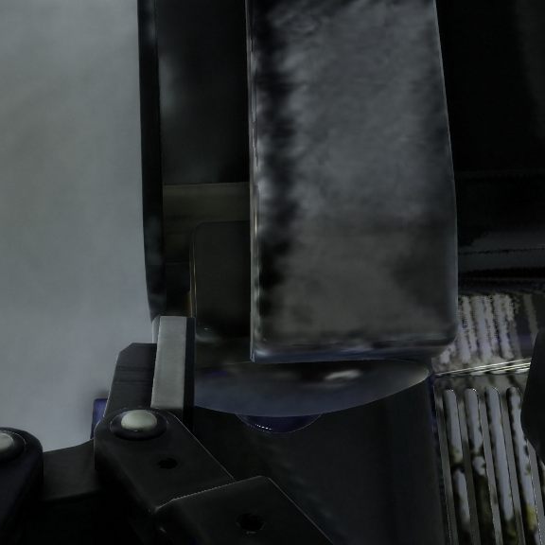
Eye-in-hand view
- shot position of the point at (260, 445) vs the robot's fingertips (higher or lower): lower
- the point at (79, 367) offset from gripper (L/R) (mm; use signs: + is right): -85
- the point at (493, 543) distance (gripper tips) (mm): 192
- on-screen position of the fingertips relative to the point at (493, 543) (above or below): above
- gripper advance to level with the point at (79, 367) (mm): 223
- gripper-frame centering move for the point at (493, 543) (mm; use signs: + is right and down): [80, 131]
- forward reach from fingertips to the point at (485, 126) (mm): 36
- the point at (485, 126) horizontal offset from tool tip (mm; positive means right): 32
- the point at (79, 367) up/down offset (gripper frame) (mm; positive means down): 114
